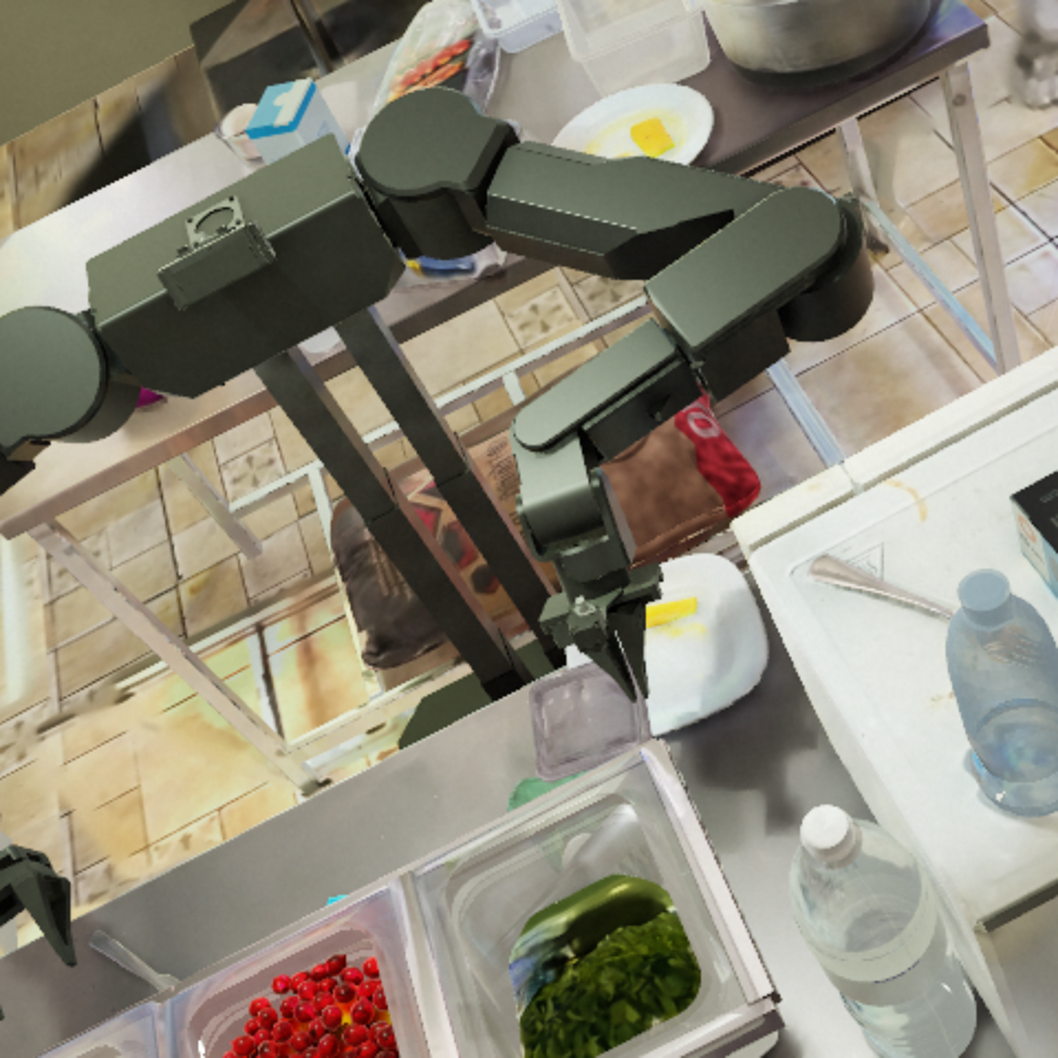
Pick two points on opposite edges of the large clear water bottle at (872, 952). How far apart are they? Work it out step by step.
True size ≈ 9.0 cm
Edges: (826, 976), (942, 919)
Size in pixels = sqrt((942 - 826)^2 + (976 - 919)^2) = 129 px
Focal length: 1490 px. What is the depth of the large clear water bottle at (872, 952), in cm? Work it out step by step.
Depth = focal length * true size / size in pixels = 1490 * 9.0 / 129 = 104.0 cm
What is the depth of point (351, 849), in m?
1.461
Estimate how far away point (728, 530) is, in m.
2.606
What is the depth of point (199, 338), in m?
1.342
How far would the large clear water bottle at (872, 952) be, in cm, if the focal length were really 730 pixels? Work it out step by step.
Depth = focal length * true size / size in pixels = 730 * 9.0 / 129 = 50.9 cm
